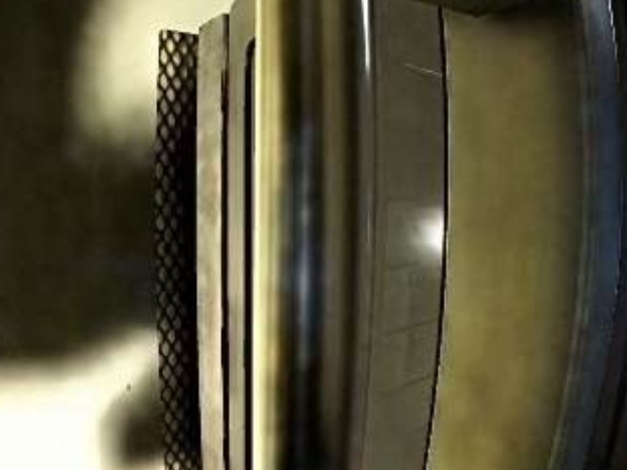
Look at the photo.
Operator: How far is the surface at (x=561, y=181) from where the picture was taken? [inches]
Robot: The camera is 2.8 inches from the surface at (x=561, y=181).
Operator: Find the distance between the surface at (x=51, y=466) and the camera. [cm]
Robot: 23.9 centimetres from the camera.
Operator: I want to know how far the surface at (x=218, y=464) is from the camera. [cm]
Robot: The camera is 25.9 centimetres from the surface at (x=218, y=464).
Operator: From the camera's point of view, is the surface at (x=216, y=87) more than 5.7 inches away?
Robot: yes
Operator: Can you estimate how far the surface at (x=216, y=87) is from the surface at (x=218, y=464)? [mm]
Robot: The distance is about 207 millimetres.
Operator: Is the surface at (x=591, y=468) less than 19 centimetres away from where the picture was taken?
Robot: yes
